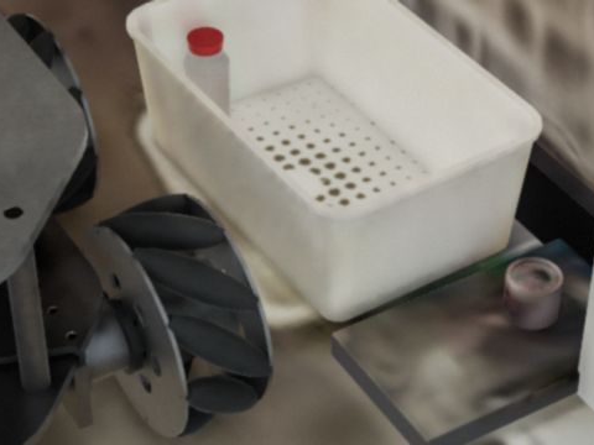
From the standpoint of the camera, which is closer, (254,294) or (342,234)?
(254,294)

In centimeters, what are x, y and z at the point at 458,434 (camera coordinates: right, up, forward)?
(12.8, -16.8, 136.8)

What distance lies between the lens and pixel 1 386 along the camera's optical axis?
4.014 ft

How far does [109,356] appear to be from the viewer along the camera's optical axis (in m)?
1.31

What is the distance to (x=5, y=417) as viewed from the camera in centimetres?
120.0

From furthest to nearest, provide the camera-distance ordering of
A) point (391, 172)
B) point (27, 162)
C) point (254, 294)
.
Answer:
point (391, 172), point (254, 294), point (27, 162)

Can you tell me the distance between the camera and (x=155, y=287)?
4.351 feet

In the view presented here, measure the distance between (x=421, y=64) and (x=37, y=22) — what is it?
14.10 inches

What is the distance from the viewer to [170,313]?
131.7 cm

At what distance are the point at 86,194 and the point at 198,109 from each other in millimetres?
127

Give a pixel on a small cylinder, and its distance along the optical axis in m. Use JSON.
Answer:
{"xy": [530, 275], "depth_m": 1.448}

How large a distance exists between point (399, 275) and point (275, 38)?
34.3 centimetres

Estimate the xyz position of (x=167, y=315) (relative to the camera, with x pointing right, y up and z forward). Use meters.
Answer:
(-0.095, -0.069, 1.268)

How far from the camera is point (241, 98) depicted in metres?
1.74

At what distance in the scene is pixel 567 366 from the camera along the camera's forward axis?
1.42 m

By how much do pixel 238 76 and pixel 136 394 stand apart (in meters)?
0.45

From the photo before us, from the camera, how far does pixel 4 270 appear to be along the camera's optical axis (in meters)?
1.08

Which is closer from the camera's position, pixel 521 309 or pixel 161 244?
pixel 161 244
